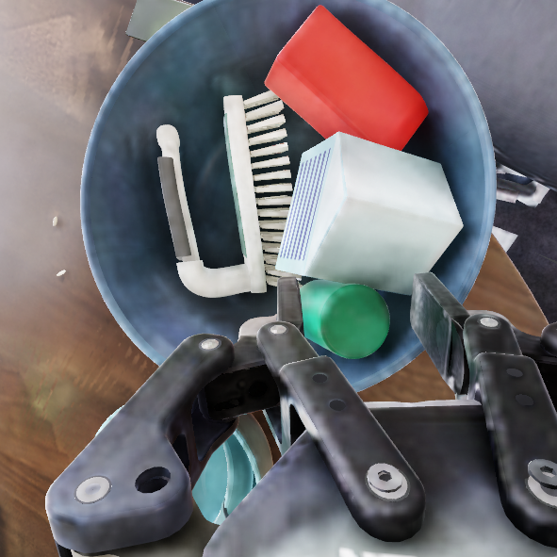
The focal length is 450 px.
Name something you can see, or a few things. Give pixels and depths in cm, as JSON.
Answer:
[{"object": "white box", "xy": [405, 205], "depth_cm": 16.5}, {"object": "white brush", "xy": [248, 222], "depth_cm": 22.4}]

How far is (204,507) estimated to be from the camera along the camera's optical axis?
0.248 metres

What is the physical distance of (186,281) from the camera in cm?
22.2

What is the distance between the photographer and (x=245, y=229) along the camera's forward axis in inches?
8.87

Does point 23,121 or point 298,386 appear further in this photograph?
point 23,121

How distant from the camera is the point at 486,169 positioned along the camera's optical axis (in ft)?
0.552

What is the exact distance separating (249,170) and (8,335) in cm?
20.3

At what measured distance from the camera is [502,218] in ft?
3.991

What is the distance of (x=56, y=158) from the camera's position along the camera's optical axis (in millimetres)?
284

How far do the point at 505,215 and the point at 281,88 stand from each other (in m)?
1.187

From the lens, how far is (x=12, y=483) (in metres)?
0.297

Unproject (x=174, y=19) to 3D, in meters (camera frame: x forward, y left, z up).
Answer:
(0.194, 0.045, 0.111)

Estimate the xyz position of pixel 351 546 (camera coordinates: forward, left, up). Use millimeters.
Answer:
(67, -11, -39)

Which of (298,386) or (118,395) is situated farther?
(118,395)

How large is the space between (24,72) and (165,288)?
0.182 m

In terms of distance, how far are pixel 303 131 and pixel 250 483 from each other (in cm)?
18.6

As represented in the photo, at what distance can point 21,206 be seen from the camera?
0.291m

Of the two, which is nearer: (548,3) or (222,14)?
(222,14)
